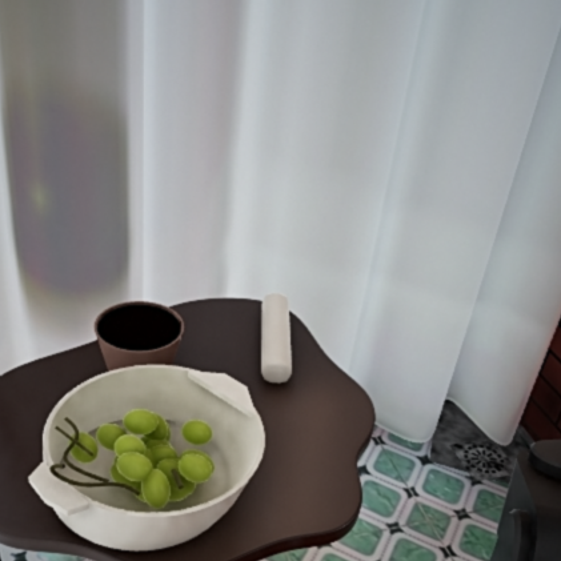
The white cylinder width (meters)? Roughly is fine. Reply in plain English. The physical width of the white cylinder comes out to 0.03 meters.
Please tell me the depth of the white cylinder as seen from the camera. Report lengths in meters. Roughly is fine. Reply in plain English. The camera sees the white cylinder at a depth of 0.78 meters.
